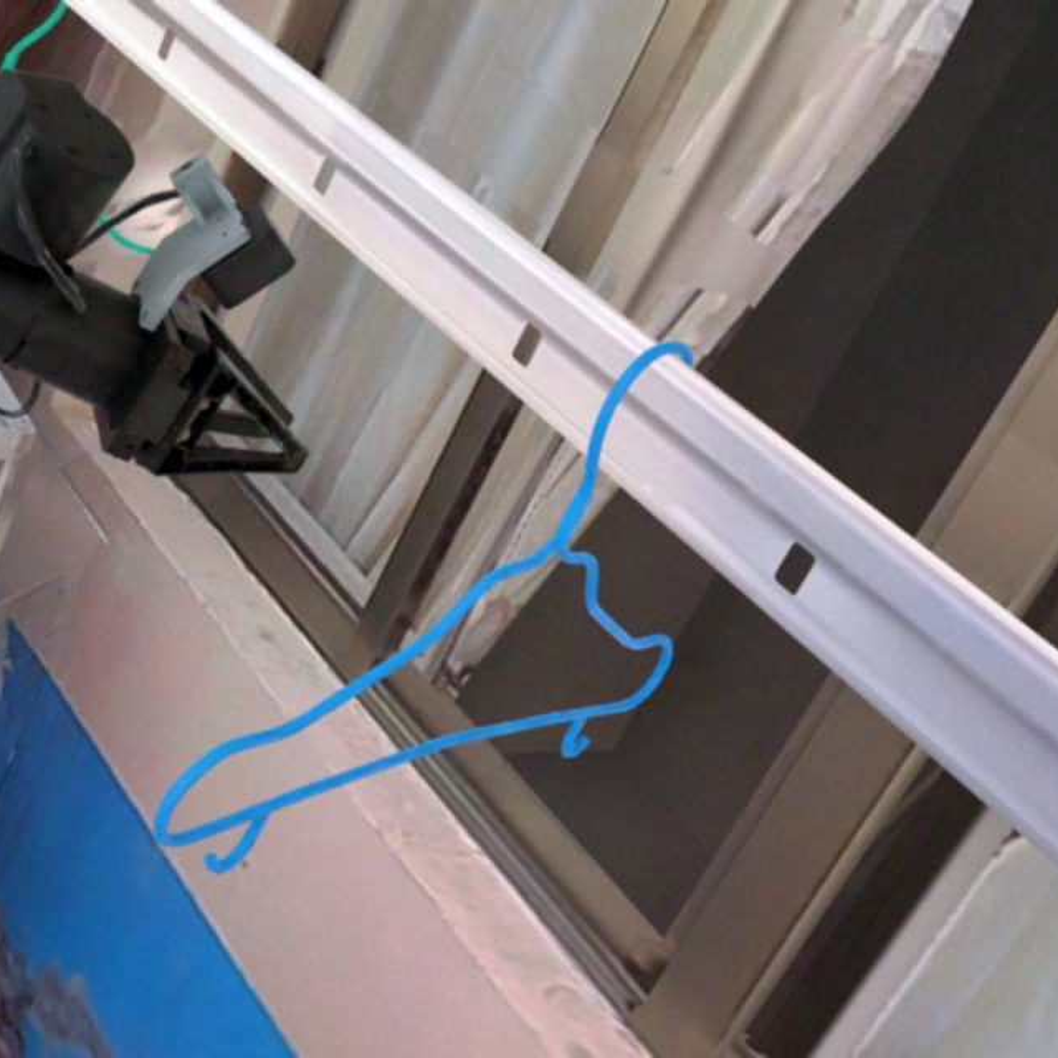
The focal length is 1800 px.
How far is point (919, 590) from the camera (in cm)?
68.9
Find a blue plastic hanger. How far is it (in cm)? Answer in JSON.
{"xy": [445, 624], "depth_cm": 79.3}
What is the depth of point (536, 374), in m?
0.857
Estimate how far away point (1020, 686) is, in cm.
65.6
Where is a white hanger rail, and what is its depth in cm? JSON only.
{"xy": [921, 637], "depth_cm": 69.7}
